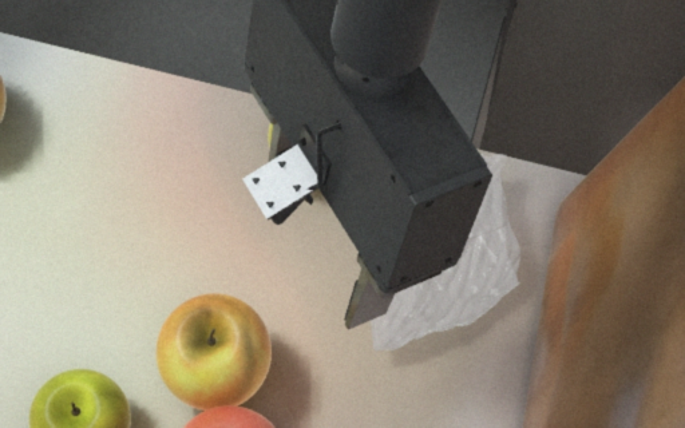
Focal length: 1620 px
Which one is deeper in the image, point (523, 74) or point (222, 222)? Point (523, 74)
How far is point (222, 222) located from the yellow apple at (206, 353)? 13.4 cm
Distance of point (272, 411) relative to point (523, 74)? 106.0 cm
